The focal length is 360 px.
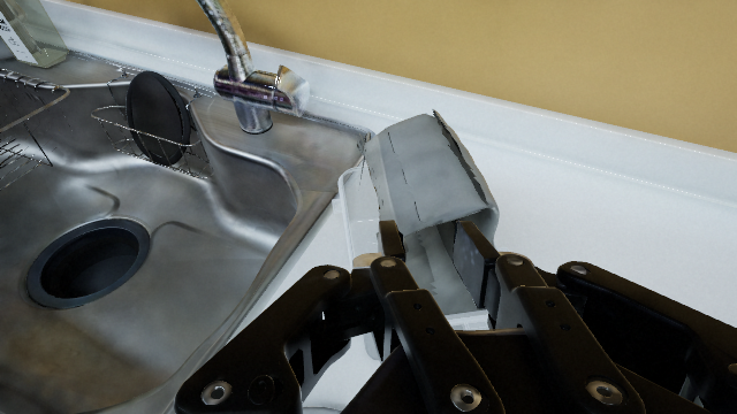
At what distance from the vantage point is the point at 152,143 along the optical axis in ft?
2.19

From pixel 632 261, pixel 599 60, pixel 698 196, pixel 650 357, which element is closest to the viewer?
pixel 650 357

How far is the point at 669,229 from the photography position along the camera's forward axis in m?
0.43

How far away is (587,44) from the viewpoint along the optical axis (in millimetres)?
424

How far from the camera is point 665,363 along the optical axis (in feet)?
0.34

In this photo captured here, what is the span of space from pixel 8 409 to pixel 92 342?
21.1 centimetres

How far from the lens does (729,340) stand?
0.08 metres

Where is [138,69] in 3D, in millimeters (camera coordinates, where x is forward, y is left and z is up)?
(671, 425, 255)

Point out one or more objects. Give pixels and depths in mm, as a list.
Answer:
- silver faucet lever handle (287, 79): 429 mm

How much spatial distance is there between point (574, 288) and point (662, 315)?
0.02 meters

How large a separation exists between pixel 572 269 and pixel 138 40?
850mm

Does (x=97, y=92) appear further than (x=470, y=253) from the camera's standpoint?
Yes

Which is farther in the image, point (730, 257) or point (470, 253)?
point (730, 257)

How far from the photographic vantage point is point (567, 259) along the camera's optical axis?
0.40m

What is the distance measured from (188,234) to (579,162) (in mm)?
646

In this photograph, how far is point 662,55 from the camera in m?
0.40

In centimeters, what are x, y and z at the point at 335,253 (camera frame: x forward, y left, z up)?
(39.3, 3.6, -5.0)

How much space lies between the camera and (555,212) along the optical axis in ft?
1.46
